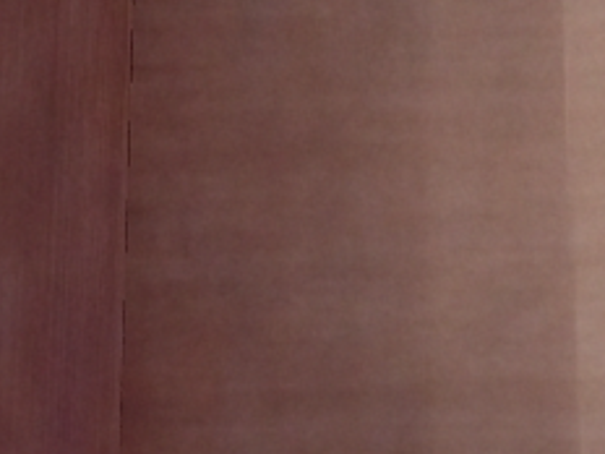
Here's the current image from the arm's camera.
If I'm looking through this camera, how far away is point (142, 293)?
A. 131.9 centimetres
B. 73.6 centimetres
B.

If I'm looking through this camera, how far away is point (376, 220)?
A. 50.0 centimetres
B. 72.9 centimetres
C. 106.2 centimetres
B.

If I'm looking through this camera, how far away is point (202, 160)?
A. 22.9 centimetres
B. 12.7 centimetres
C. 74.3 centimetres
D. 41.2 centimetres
C.

